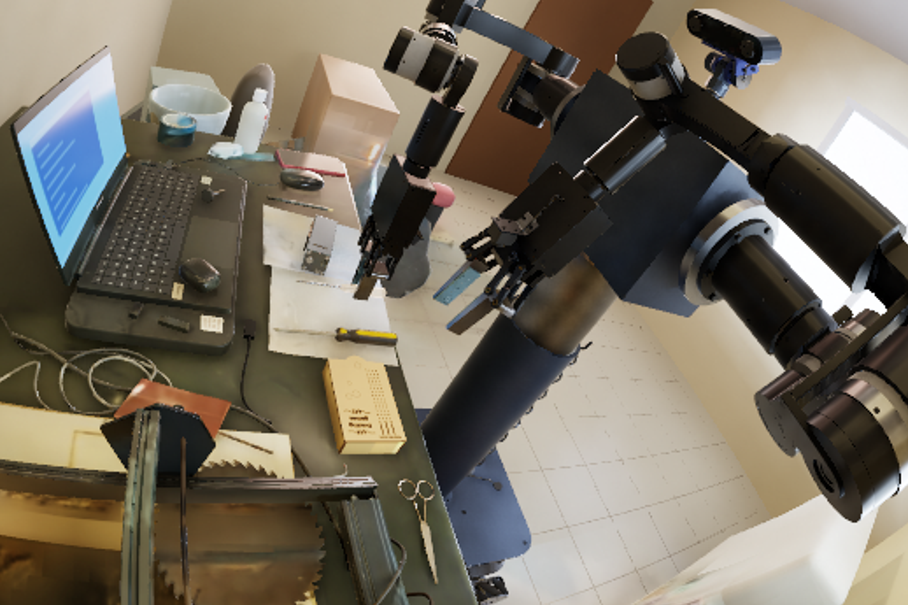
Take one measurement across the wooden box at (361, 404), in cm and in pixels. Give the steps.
Actual size ≈ 9.0 cm
Edges: (329, 411), (394, 398)
Size in pixels = √((394 - 329)² + (411 - 398)²) = 66 px
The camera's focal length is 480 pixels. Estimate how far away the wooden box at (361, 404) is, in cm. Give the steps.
Distance = focal length · actual size / size in pixels = 480 · 9.0 / 66 = 65.5 cm
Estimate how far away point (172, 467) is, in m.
0.391
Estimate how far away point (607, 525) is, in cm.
171.8
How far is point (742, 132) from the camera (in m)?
0.334
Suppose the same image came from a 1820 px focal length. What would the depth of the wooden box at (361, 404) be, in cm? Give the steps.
Distance = focal length · actual size / size in pixels = 1820 · 9.0 / 66 = 248.2 cm
